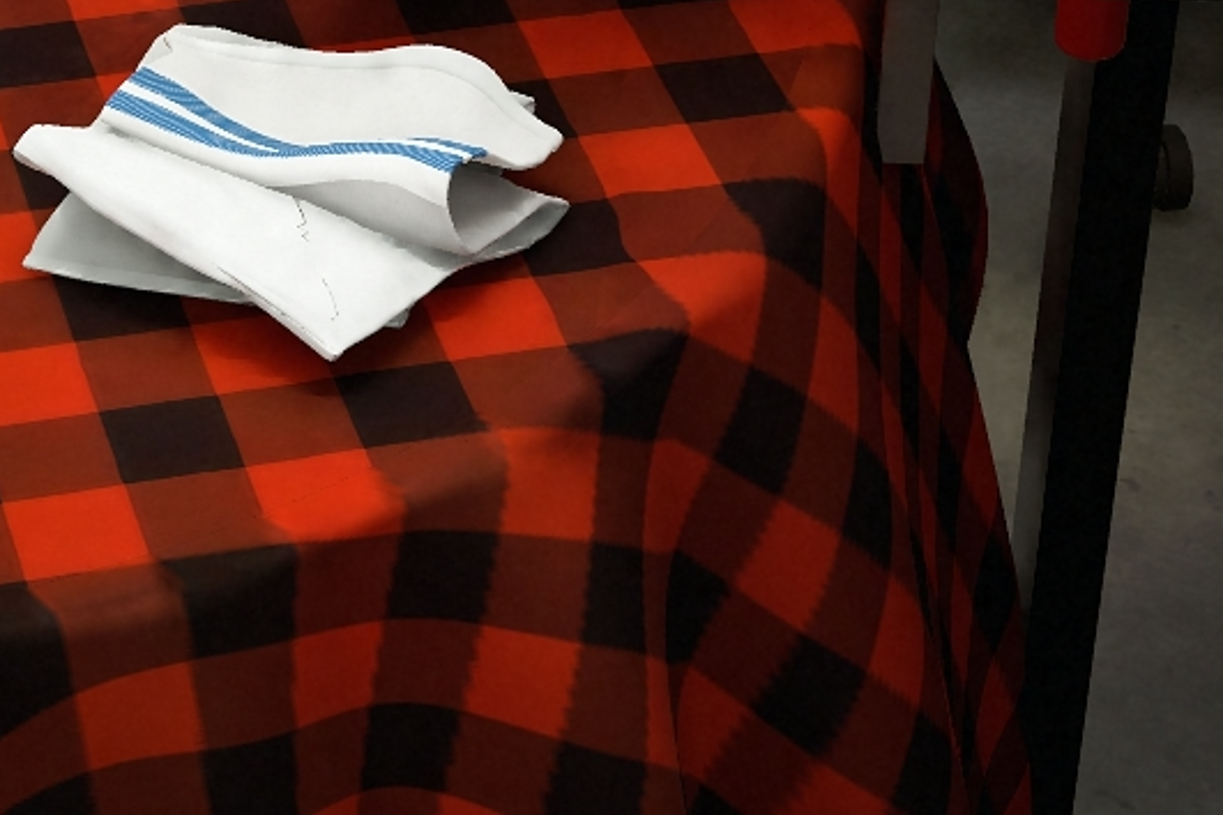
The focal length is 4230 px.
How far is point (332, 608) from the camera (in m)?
1.365
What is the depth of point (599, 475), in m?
1.414
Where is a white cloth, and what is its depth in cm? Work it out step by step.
Position in the image: (196, 212)
Opposite edges: (46, 174), (560, 218)
Span in pixels = sqrt((560 - 46)**2 + (218 - 174)**2) = 516 px
Actual span ~ 18.4 cm
Depth = focal length * actual span / span in pixels = 4230 * 18.4 / 516 = 150.8 cm
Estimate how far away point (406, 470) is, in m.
1.375
